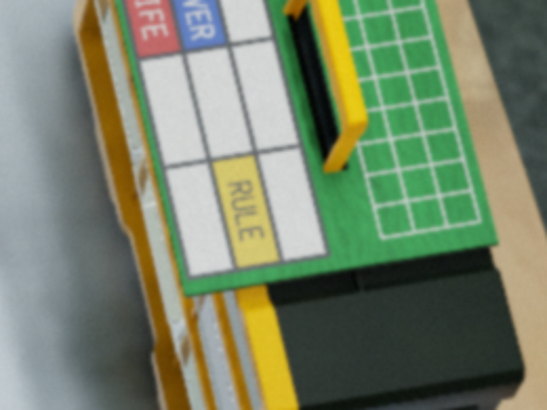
Prompt: So how far away from us is point column 419, row 26 in this picture?
[1] 2.92 m
[2] 6.05 m
Response: [1]

Prompt: Say the depth of the green rectangular panel near column 266, row 162.
[1] 2.87 m
[2] 1.76 m
Response: [1]

Prompt: How far does point column 426, row 291 lie from the point of view of this shot?
[1] 11.82 m
[2] 2.86 m
[3] 5.82 m
Response: [2]

Prompt: Need depth of point column 306, row 104 from the camera.
[1] 4.11 m
[2] 2.03 m
[3] 5.84 m
[4] 2.89 m
Response: [4]

Prompt: What's the camera's distance to point column 282, row 123?
[1] 5.99 m
[2] 12.43 m
[3] 2.88 m
Response: [3]

Prompt: What distance separates point column 282, row 123 from point column 419, row 26?
[1] 0.03 m
[2] 0.05 m
[3] 0.01 m
[4] 0.11 m
Response: [4]

